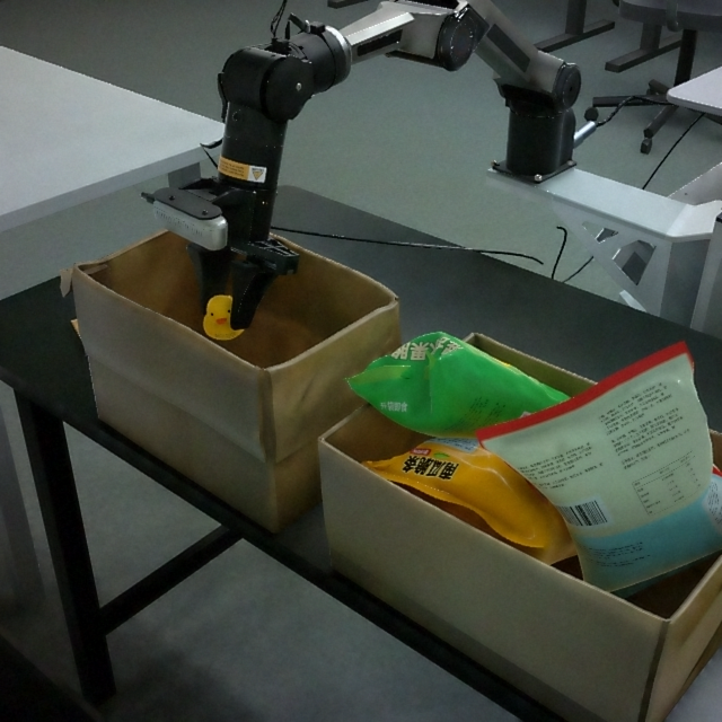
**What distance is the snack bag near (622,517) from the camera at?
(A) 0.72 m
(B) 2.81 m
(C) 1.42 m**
A

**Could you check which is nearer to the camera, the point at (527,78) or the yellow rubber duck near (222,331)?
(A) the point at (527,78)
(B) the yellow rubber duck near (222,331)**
B

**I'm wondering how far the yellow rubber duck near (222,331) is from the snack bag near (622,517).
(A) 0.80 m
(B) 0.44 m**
B

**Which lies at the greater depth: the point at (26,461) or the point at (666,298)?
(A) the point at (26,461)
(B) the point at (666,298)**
A

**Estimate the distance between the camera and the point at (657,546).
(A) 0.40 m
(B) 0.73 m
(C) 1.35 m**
B

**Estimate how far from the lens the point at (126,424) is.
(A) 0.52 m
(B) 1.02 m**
B

